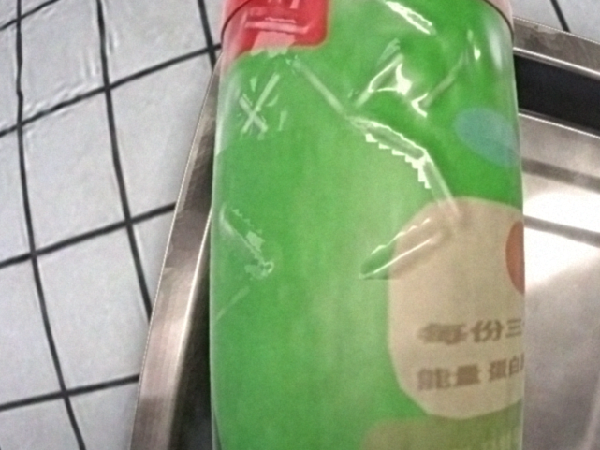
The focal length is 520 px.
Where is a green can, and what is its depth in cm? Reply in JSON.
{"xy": [343, 349], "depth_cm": 7.8}
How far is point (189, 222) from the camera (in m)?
0.13
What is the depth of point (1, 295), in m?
0.15
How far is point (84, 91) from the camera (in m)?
0.15
